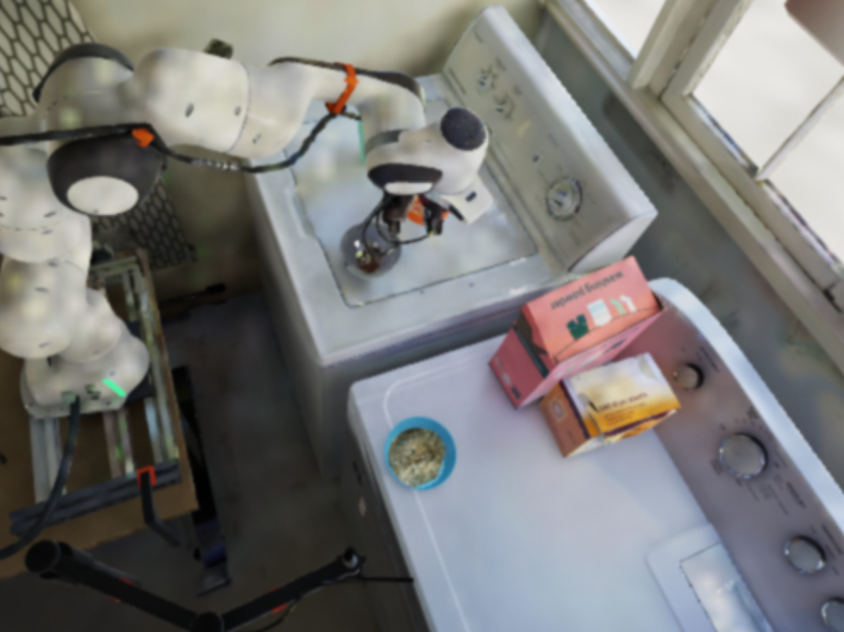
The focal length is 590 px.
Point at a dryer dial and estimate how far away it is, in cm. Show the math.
Location: (749, 458)
Endpoints: (729, 470), (758, 440)
Size in pixels = √((758 − 729)² + (470 − 440)²) = 42 px
Actual size ≈ 7.1 cm
Depth = focal length × actual size / size in pixels = 590 × 7.1 / 42 = 99.7 cm
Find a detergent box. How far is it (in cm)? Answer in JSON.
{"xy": [553, 343], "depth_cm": 90.3}
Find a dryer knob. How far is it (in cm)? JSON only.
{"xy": [804, 556], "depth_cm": 89.0}
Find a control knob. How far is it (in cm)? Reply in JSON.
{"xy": [843, 614], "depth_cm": 85.1}
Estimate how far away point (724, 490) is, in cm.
99.6
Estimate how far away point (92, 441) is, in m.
1.134
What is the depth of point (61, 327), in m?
0.835
